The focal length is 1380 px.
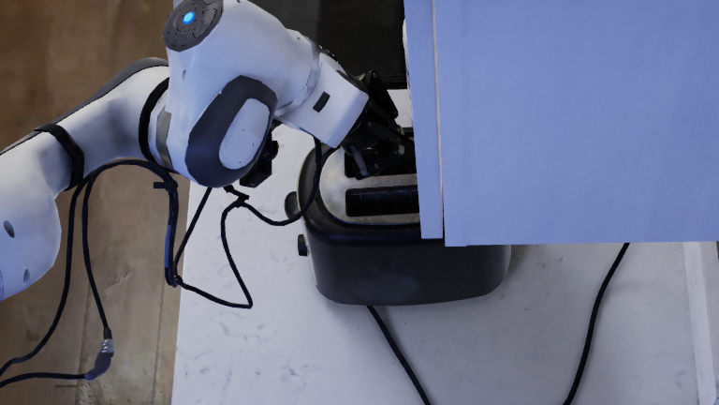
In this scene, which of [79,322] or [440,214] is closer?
[440,214]

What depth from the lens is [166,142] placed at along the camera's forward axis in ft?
4.284

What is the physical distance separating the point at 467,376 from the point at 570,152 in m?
0.639

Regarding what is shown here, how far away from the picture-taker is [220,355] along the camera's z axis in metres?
1.710

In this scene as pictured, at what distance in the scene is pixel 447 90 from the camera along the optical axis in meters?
1.009

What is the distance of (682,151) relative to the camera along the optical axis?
1.082m

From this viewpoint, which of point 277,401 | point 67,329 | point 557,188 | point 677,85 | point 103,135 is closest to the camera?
point 677,85

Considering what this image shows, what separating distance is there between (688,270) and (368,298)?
0.395m

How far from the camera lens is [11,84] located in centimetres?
303.9

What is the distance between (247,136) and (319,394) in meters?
0.479

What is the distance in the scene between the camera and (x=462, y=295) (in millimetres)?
1690

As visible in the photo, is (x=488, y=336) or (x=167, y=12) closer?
(x=488, y=336)

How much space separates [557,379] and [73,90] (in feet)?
5.492

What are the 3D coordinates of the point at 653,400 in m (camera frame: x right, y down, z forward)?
(0.351, 0.236, 1.642)

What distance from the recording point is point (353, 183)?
1591 millimetres

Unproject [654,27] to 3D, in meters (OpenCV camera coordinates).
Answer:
(0.201, -0.119, 0.937)

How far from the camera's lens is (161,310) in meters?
2.754
